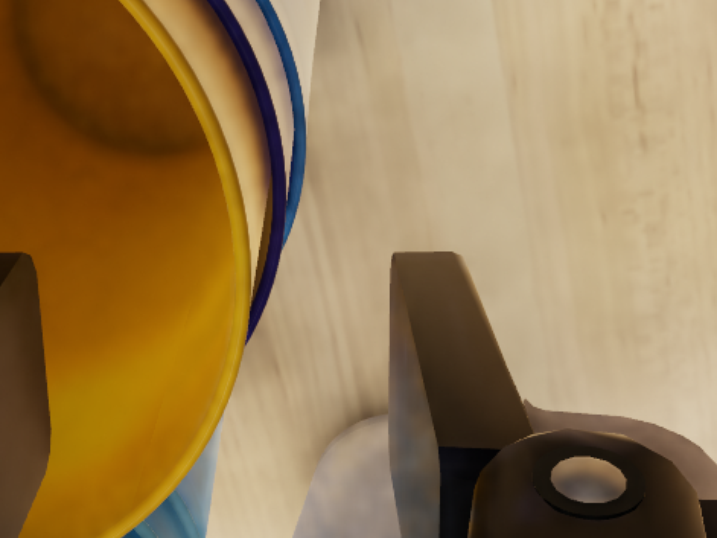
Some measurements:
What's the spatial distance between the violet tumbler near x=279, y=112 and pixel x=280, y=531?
0.252 m
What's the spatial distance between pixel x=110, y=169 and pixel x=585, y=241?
0.143 m
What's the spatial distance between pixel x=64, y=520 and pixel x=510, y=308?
0.217 m
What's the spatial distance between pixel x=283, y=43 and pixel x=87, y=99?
0.116 m
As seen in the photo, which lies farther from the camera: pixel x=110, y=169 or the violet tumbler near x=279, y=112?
pixel x=110, y=169
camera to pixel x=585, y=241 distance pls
0.341 m
